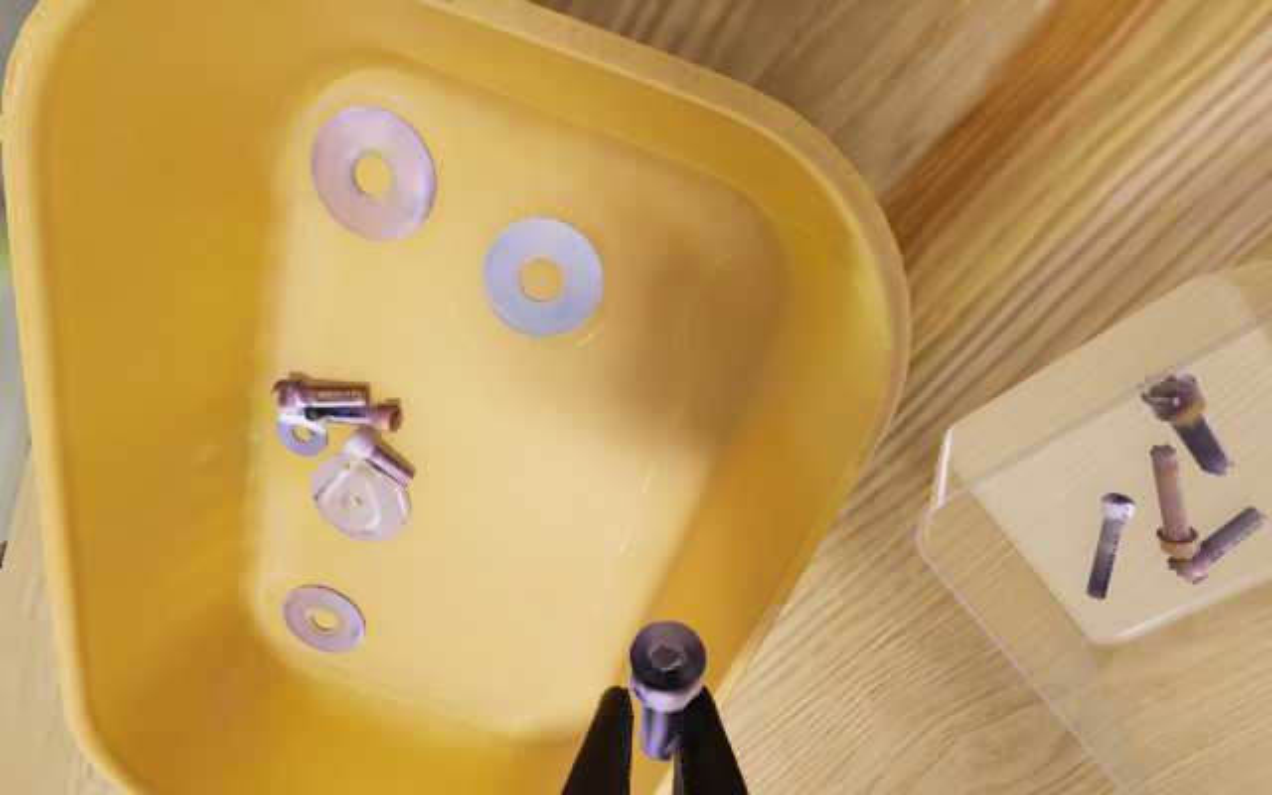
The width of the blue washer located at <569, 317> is 1.3 inches.
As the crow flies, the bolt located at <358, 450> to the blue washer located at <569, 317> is 3.0 inches.
